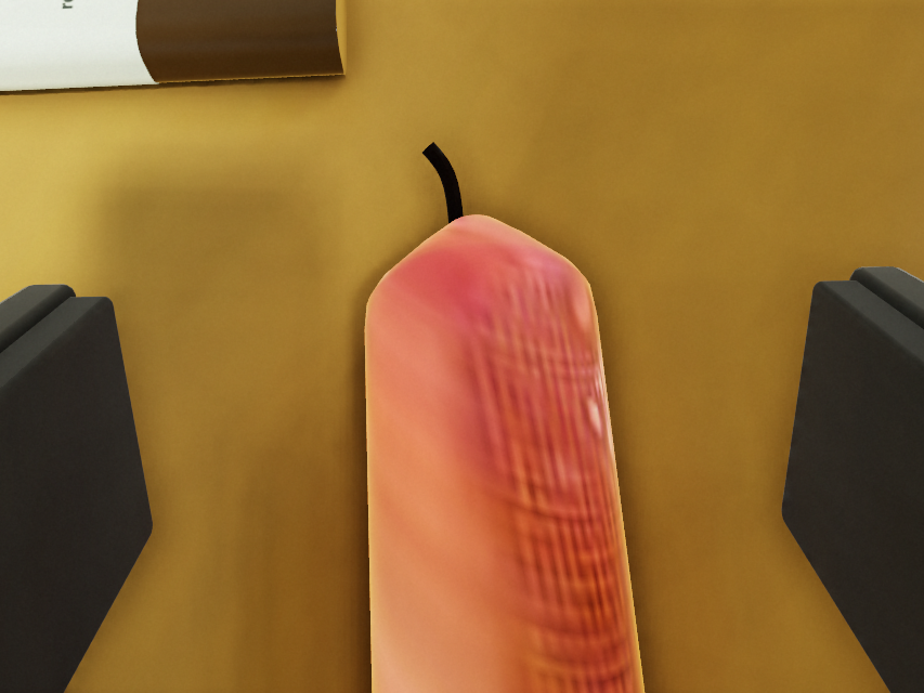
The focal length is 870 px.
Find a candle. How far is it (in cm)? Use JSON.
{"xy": [469, 547], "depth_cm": 7.7}
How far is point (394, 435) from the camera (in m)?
0.08
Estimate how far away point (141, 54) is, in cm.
11.8
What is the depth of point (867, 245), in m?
0.12
